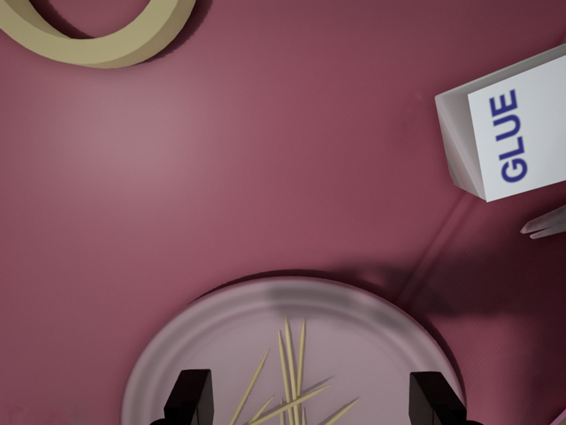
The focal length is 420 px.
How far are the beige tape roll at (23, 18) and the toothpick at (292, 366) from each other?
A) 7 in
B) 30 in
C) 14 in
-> A
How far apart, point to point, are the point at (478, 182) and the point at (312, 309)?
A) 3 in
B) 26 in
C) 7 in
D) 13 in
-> A
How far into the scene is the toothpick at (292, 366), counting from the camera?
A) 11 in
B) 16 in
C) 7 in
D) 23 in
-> C
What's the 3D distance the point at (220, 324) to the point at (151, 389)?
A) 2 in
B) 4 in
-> A
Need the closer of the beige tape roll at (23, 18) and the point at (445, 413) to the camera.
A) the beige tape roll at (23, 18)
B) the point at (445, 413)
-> B
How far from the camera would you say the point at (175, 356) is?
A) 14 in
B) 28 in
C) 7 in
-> C
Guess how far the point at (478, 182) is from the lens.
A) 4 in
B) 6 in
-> B
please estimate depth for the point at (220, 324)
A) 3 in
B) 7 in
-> B
